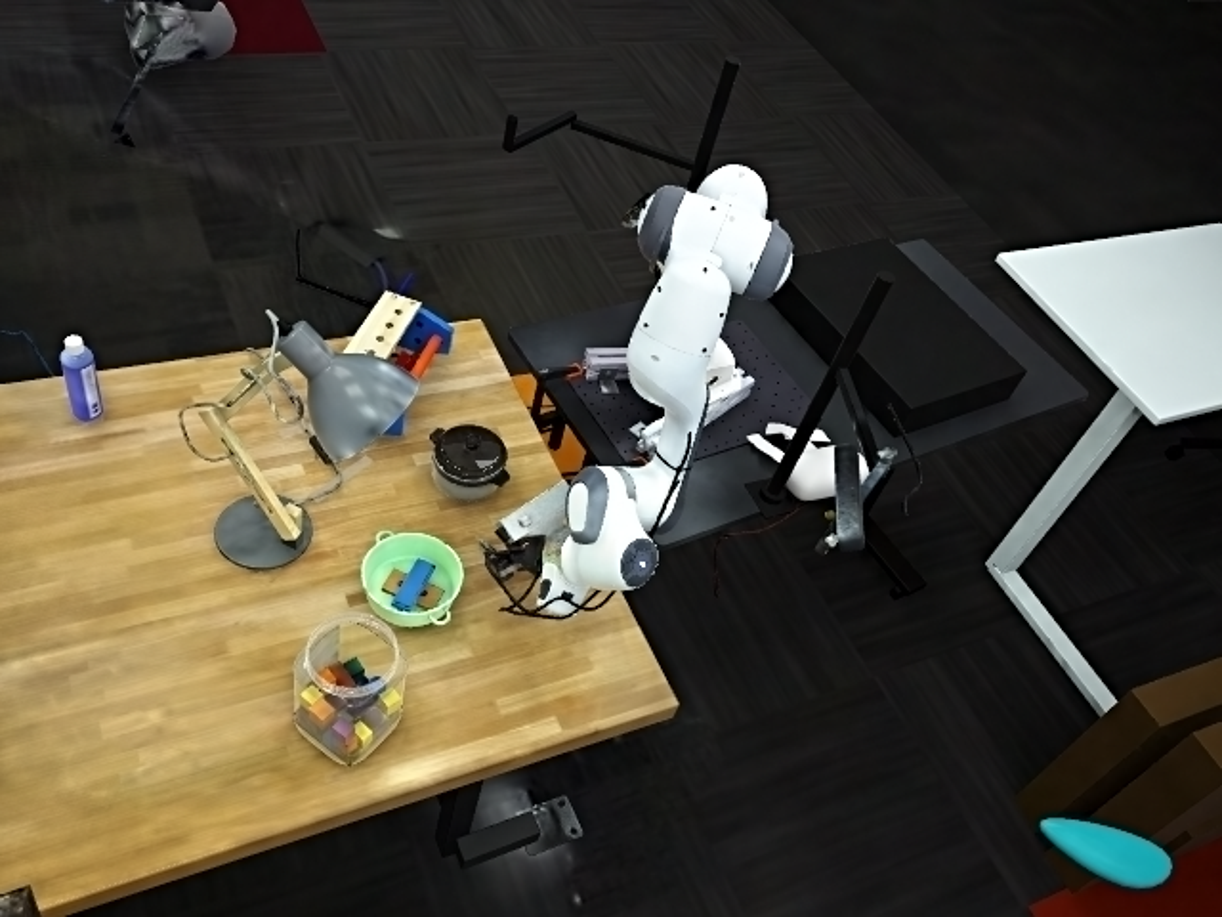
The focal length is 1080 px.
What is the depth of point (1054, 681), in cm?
284.3
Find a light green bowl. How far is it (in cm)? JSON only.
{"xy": [401, 553], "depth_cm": 173.5}
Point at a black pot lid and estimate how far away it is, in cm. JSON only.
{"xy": [451, 451], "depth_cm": 181.7}
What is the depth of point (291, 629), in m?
1.622
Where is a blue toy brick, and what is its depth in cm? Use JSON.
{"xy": [419, 572], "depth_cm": 170.6}
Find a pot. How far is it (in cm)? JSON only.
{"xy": [464, 491], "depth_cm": 182.9}
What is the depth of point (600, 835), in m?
2.304
